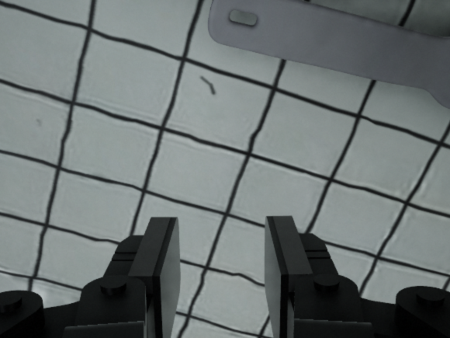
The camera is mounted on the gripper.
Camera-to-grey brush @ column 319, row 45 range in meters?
Approx. 0.249 m.

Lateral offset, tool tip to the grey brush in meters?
Right: 0.040 m.

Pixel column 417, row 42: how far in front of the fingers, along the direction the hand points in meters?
Approx. 0.117 m.

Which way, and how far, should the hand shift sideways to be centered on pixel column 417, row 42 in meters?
Right: 0.083 m.

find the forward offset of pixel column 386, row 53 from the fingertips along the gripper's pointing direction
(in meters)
Approx. 0.117 m.

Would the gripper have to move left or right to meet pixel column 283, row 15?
Right.

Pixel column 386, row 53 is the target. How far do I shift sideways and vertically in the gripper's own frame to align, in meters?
Right: 0.070 m, then up: 0.041 m.

